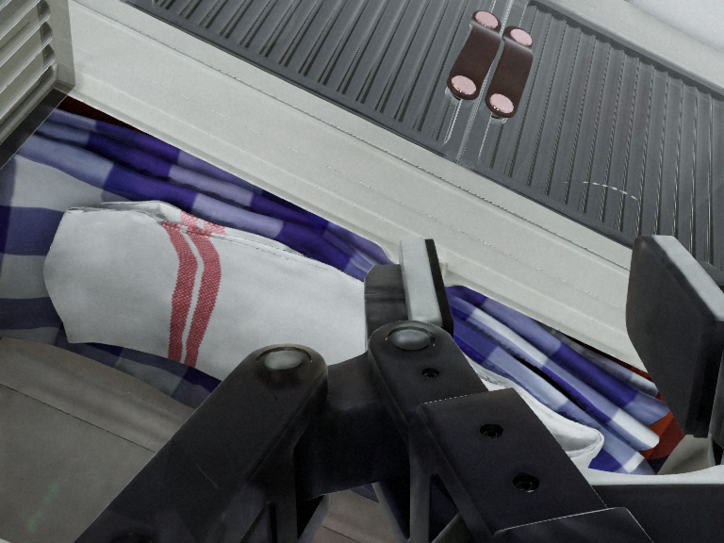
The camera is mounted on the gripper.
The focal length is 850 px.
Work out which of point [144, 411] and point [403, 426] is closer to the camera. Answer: Point [403, 426].
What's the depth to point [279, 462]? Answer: 10.3 centimetres.
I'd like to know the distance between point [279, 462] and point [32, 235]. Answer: 40.4 centimetres.
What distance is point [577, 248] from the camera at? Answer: 44.7 centimetres.
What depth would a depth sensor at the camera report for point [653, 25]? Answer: 61.8 centimetres.
